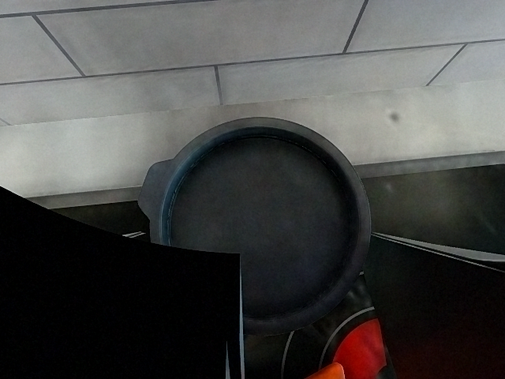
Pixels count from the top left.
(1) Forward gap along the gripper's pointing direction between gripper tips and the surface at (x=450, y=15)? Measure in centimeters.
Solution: 4.7 cm
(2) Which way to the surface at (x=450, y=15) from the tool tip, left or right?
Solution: right
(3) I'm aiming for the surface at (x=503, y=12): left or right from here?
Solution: right
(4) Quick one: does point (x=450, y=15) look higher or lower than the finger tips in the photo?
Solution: higher
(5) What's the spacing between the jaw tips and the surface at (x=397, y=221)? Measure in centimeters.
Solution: 6.8 cm
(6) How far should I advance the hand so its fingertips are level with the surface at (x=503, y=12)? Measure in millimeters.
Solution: 49 mm
